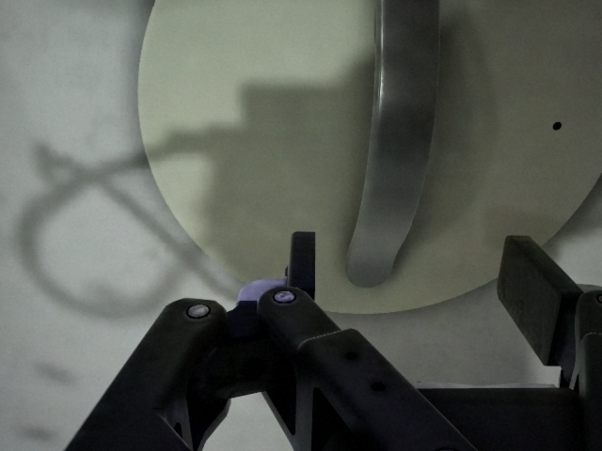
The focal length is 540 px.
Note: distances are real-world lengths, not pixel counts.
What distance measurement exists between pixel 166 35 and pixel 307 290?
0.12 m

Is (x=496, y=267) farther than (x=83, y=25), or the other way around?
(x=496, y=267)

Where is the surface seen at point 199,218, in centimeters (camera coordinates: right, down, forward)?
(-4.6, -0.3, 24.6)

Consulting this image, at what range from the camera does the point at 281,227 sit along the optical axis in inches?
9.82

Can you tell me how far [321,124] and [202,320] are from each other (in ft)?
0.43

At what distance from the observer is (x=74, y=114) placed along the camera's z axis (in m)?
0.23

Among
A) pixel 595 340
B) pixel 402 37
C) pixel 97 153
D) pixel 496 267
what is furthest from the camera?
pixel 496 267

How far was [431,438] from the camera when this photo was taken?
0.08 meters

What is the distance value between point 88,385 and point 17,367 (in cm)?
4.0

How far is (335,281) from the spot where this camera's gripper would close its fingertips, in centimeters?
9.7

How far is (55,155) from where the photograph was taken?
0.796 feet

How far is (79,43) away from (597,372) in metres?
0.21

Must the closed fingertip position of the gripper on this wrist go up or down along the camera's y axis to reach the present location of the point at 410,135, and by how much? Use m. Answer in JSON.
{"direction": "up", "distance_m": 0.041}

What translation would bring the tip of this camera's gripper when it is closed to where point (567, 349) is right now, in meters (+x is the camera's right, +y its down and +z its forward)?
(0.031, 0.021, -0.042)

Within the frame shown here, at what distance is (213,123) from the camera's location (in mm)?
222

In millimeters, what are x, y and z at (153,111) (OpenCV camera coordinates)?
(-60, -46, 219)

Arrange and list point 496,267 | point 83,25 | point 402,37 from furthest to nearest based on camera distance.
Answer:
point 496,267, point 83,25, point 402,37

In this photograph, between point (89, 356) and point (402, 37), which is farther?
point (89, 356)

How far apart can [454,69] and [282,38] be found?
69mm

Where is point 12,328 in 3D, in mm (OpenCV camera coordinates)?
(-156, 56, 294)

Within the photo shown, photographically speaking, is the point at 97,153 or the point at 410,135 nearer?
the point at 410,135

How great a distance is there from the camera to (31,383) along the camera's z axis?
1.036 ft

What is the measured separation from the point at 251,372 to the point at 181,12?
14.1 centimetres

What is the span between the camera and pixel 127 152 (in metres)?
0.24

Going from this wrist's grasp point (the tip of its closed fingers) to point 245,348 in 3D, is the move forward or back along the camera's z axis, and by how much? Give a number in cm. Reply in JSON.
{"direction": "back", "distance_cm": 5.5}

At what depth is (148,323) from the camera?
0.970 ft

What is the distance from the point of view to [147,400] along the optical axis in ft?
0.30
